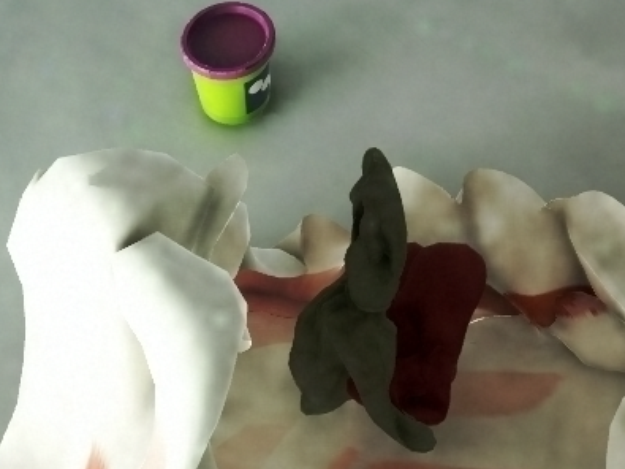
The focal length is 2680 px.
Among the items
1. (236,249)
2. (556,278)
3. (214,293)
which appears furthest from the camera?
(556,278)

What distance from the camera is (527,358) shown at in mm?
1317

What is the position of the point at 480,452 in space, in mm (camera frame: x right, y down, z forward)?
(81, 105, 1288)

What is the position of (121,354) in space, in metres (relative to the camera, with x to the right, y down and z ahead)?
(-0.081, 0.051, 1.133)

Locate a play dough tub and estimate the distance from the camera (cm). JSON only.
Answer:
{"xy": [247, 89], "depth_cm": 139.3}

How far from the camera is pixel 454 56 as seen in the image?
4.729 feet

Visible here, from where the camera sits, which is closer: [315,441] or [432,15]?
[315,441]

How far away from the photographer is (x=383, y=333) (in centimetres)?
120.4

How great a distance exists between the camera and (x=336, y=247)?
4.278 feet

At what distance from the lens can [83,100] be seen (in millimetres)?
1433

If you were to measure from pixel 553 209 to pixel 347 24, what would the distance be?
0.23m

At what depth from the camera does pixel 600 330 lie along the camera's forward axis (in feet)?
4.23

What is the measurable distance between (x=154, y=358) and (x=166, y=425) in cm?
2.8

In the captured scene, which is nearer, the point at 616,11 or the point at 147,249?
the point at 147,249

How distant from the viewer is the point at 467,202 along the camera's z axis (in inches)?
51.33

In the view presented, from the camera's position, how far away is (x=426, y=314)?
124.6 cm

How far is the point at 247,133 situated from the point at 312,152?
3.7 cm

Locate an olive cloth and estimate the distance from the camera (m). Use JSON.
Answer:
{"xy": [364, 335], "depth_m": 1.213}

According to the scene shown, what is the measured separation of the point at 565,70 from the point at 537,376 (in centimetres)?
20.0
